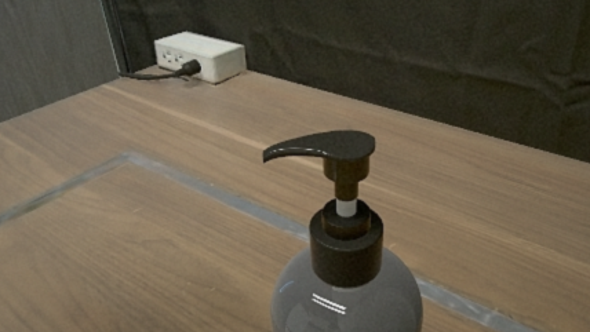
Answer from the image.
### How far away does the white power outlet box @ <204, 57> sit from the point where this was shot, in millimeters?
735 millimeters

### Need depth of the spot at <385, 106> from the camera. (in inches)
26 inches

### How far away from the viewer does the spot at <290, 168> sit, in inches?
22 inches

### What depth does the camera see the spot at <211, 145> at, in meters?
0.60 meters

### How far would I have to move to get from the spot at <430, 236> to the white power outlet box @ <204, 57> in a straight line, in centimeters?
45 centimeters

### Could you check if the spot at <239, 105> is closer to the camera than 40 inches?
Yes

